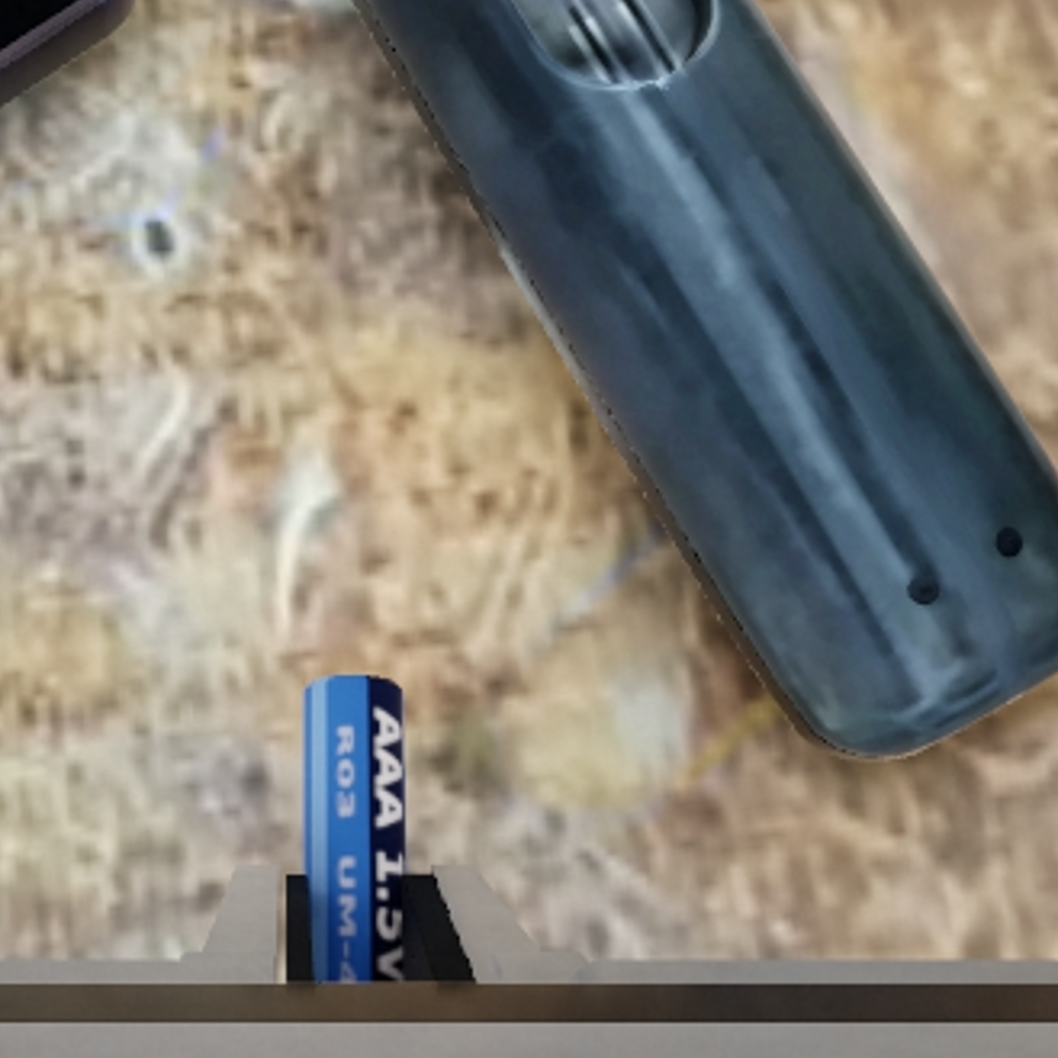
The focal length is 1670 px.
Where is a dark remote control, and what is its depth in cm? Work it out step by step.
Pixel: (766, 368)
Endpoints: (537, 290), (829, 112)
Apparent span = sqrt((829 - 537)^2 + (290 - 112)^2) = 342 px
True span ≈ 4.3 cm
Distance = focal length * true span / apparent span = 1670 * 4.3 / 342 = 21.0 cm
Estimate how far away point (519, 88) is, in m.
0.21
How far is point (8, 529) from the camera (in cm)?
21.7
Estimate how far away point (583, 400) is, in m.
0.23
